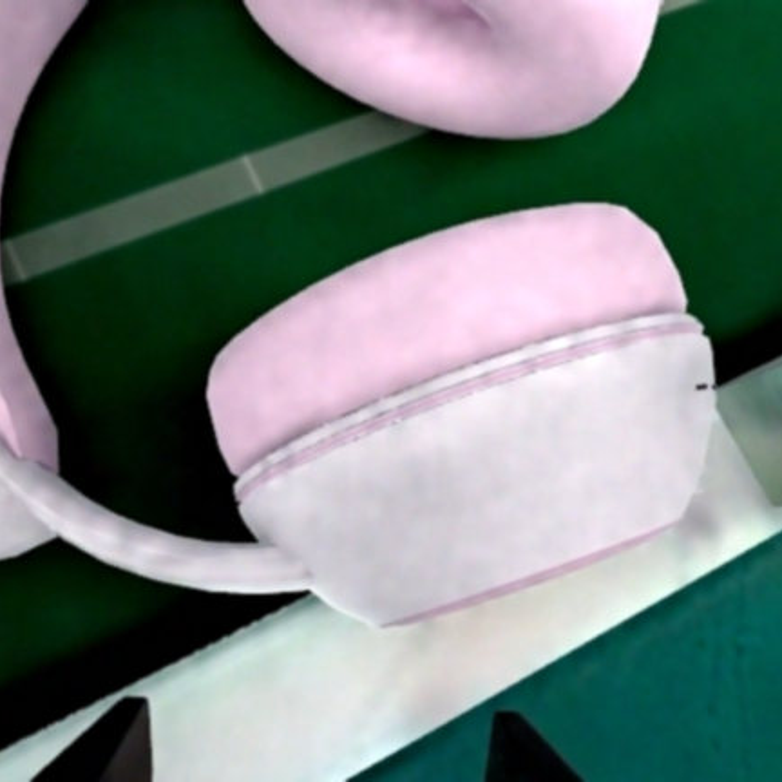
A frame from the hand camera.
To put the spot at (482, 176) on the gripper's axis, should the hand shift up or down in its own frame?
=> Shift up.
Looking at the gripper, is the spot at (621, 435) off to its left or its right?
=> From what I can see, right.
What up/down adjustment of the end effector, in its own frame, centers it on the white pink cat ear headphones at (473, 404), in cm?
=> Go 2.3 cm up.
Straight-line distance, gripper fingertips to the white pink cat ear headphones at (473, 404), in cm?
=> Distance is 5.9 cm.
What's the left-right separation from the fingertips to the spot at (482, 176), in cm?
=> Best guess: 4.1 cm right.
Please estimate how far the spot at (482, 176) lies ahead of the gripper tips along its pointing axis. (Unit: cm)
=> Looks like 16.9 cm.
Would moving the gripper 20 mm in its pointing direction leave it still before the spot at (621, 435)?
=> yes
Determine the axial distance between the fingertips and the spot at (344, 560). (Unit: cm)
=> Something like 5.0 cm.
